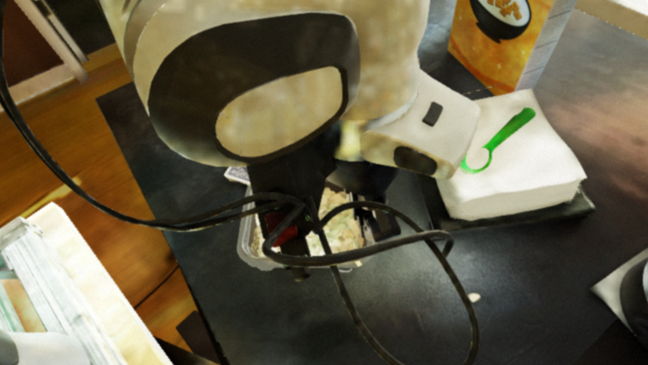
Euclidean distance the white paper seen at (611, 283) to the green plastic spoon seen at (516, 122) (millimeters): 243
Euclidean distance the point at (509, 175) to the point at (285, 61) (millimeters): 426
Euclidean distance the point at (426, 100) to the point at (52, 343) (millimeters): 432
